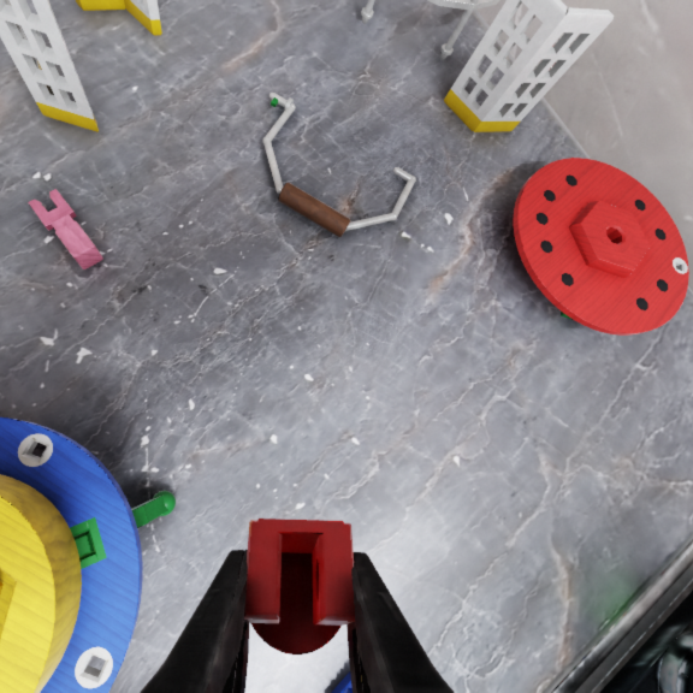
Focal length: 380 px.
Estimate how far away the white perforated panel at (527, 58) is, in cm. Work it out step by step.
Physical size ≈ 7.5 cm
Endpoints: (491, 25), (554, 83)
Apparent size = √((554 − 491)² + (83 − 25)²) = 86 px
Depth = focal length × physical size ÷ apparent size = 380 × 7.5 ÷ 86 = 33.1 cm
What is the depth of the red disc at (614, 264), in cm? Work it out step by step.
Physical size ≈ 16.3 cm
Endpoints: (537, 170), (664, 324)
Apparent size = √((664 − 537)² + (324 − 170)²) = 200 px
Depth = focal length × physical size ÷ apparent size = 380 × 16.3 ÷ 200 = 31.0 cm
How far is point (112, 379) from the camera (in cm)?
26.1
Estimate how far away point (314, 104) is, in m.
0.350
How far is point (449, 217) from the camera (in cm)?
34.4
